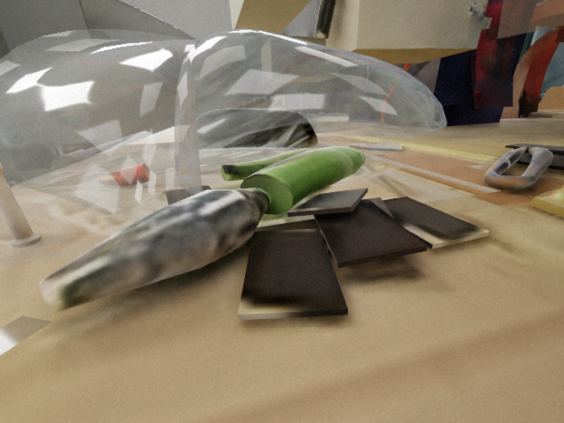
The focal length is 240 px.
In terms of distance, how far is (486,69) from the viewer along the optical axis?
0.38 metres

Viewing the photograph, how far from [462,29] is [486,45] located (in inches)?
6.00

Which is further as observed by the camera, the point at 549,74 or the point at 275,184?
the point at 549,74

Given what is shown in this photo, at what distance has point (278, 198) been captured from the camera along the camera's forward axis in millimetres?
88

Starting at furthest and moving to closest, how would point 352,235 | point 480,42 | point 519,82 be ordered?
point 519,82 > point 480,42 > point 352,235

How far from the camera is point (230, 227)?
6.5 cm

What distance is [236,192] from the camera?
3.05 inches

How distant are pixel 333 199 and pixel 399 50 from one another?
0.983ft

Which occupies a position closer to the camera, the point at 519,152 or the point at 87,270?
the point at 87,270

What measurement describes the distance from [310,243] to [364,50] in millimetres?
301

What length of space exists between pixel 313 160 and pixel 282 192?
3.1 cm

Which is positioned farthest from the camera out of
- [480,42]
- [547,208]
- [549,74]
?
[549,74]

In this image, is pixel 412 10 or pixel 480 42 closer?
pixel 412 10

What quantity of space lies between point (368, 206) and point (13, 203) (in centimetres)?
12.2

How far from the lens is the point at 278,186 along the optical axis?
0.283ft

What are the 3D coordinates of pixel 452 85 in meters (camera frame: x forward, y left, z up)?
(0.405, -0.294, 0.218)

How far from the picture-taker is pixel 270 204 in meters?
0.09

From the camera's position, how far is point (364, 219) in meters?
0.08

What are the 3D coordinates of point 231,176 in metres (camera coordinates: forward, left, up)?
(0.122, 0.026, 0.018)

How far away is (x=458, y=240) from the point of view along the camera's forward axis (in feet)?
0.24

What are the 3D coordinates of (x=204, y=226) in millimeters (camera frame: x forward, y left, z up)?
(60, 20, -4)

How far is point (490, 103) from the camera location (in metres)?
0.39

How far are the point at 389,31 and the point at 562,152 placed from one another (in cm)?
20.6
